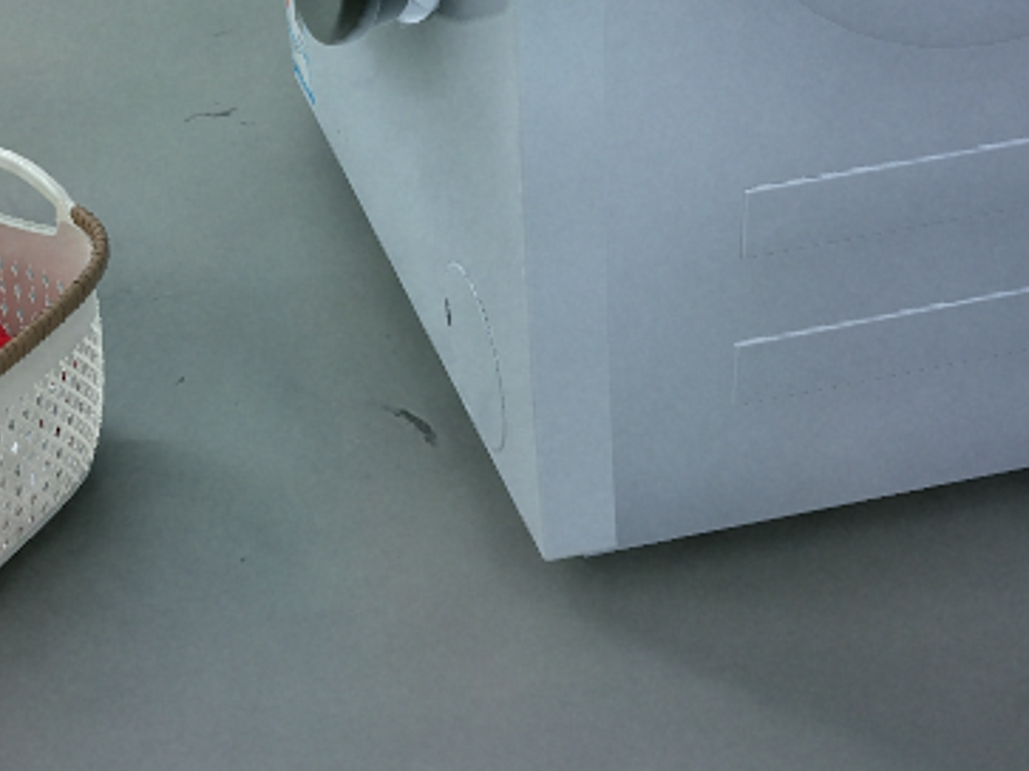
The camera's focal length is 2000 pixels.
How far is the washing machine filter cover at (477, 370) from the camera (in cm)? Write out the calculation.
Real size ≈ 11.0 cm
Edges: (450, 261), (498, 452)
Size in pixels = sqrt((498 - 450)^2 + (452 - 261)^2) = 197 px
Distance from the camera = focal length * real size / size in pixels = 2000 * 11.0 / 197 = 111.7 cm
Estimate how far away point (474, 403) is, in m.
1.142
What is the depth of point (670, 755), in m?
0.978
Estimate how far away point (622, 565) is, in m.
1.097
